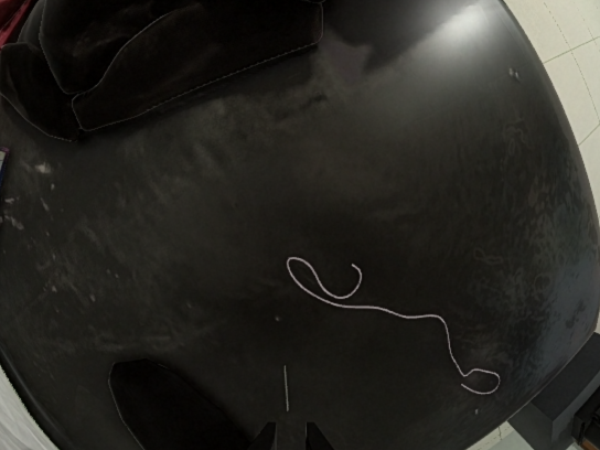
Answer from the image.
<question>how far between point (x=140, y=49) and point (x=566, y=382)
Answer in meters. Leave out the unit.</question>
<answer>0.509</answer>
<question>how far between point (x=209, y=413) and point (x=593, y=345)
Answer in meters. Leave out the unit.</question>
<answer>0.451</answer>
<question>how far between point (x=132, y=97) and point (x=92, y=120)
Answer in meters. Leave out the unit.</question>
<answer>0.029</answer>
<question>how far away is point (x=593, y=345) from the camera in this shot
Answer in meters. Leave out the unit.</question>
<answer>0.222</answer>
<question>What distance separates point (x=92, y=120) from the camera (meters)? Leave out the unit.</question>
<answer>0.124</answer>
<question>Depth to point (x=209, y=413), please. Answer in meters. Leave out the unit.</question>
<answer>0.152</answer>
